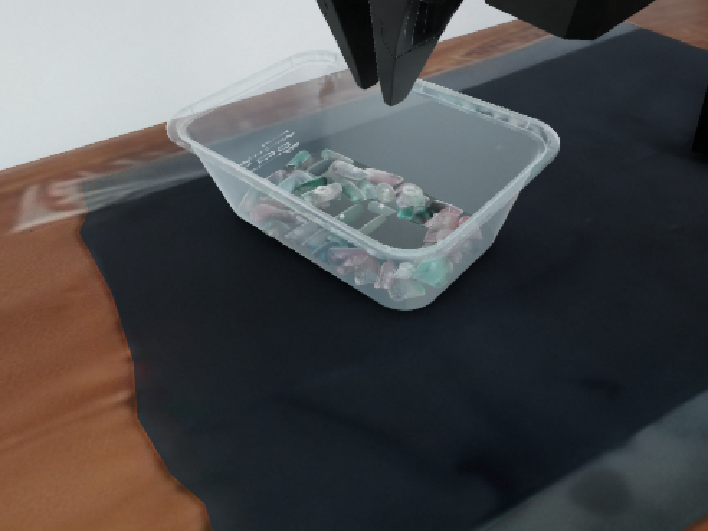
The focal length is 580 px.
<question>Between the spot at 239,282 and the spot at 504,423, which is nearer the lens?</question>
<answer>The spot at 504,423</answer>
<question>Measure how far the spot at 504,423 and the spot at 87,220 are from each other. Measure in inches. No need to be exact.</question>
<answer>Roughly 10 inches</answer>
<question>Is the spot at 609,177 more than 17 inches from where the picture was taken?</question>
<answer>No</answer>
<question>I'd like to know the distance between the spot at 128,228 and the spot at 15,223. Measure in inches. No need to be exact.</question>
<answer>Roughly 3 inches</answer>
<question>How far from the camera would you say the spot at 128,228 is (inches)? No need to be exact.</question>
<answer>Roughly 13 inches</answer>
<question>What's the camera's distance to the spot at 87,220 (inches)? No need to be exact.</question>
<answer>Roughly 13 inches</answer>
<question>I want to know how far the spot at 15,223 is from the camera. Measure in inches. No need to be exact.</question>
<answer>Roughly 13 inches</answer>
